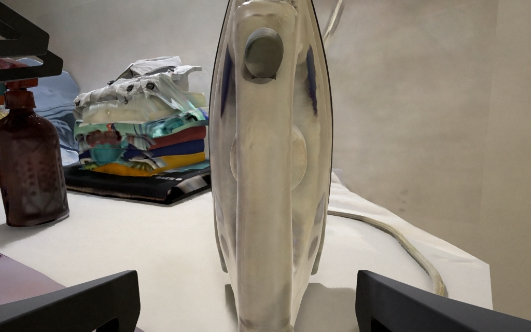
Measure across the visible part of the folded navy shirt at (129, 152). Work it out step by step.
Physical size ≈ 23.2 cm
Endpoints: (78, 157), (204, 146)
Apparent size = sqrt((204 - 78)^2 + (157 - 146)^2) = 126 px
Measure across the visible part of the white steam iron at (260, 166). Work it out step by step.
Physical size ≈ 8.7 cm
Endpoints: (209, 166), (331, 166)
Apparent size = 331 - 209 = 122 px
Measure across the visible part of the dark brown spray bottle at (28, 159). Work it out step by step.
Physical size ≈ 14.5 cm
Endpoints: (21, 109), (38, 225)
Apparent size = sqrt((38 - 21)^2 + (225 - 109)^2) = 117 px
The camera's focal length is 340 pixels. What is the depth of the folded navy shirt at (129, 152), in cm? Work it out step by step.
Depth = focal length * physical size / apparent size = 340 * 23.2 / 126 = 62.6 cm
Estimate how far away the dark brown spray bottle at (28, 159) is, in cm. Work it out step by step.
Depth = focal length * physical size / apparent size = 340 * 14.5 / 117 = 42.1 cm
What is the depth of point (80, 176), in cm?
60.1
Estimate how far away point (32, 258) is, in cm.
34.2
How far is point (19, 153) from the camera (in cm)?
40.9
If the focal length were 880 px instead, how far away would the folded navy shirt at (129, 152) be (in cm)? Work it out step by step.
Depth = focal length * physical size / apparent size = 880 * 23.2 / 126 = 162.0 cm
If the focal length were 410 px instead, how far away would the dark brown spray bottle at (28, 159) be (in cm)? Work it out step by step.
Depth = focal length * physical size / apparent size = 410 * 14.5 / 117 = 50.8 cm
